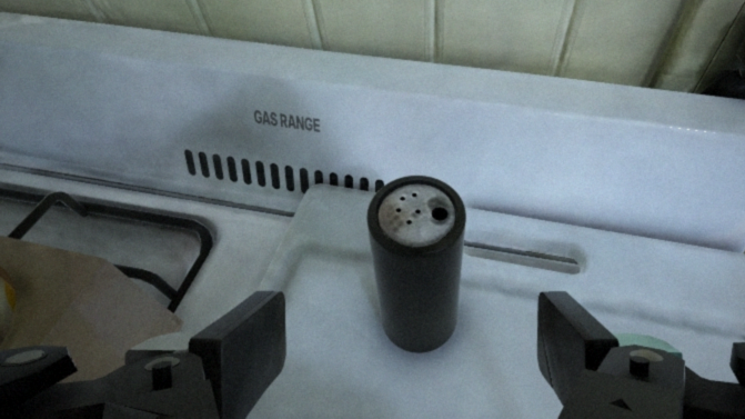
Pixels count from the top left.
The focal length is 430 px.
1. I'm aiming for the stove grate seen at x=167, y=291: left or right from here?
That's left.
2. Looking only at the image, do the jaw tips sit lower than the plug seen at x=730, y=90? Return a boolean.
True.
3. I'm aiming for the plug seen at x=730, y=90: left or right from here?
That's right.
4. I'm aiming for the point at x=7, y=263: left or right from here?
That's left.
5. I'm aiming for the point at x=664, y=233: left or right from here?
That's right.
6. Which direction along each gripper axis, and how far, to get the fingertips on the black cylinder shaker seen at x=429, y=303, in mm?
It's 5 mm right, 12 mm down and 50 mm forward in the gripper's frame.
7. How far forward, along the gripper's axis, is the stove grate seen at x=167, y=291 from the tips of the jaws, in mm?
149 mm more.
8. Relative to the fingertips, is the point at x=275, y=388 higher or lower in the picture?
In the picture, the point at x=275, y=388 appears lower than the fingertips.
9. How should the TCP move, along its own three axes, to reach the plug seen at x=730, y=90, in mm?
The fingertips will meet the plug seen at x=730, y=90 after a gripper-frame move of 181 mm right, 89 mm up and 126 mm forward.
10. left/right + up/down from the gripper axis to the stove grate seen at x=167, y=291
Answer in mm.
The alignment correction needed for the stove grate seen at x=167, y=291 in the gripper's frame is 163 mm left and 35 mm down.
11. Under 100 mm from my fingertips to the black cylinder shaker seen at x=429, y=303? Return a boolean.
True
